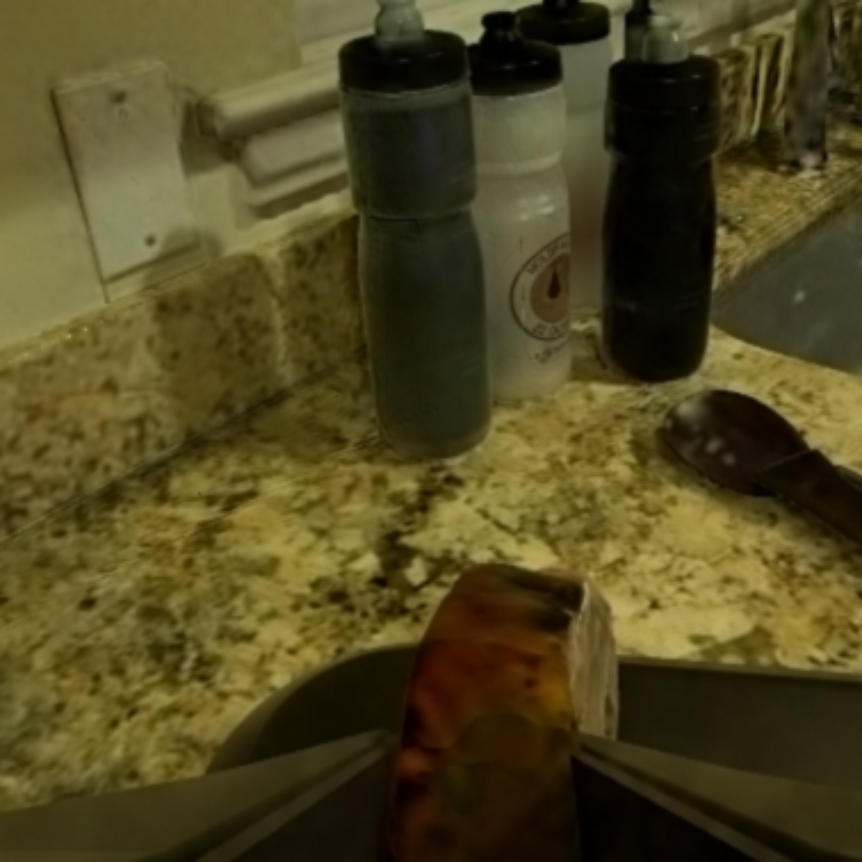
Operator: What's the grasp width for the black bottle at x=635, y=238? (Unit: cm) Number only.
Robot: 7.2
Operator: The grey water bottle at x=420, y=361 width? (Unit: cm) Number only.
Robot: 6.8
Operator: Okay, and how long is the black bottle at x=635, y=238? (Unit: cm) Number only.
Robot: 17.7
Operator: What distance is the grey water bottle at x=420, y=361 from the camera at? (Unit: cm) Number only.
Robot: 58.1
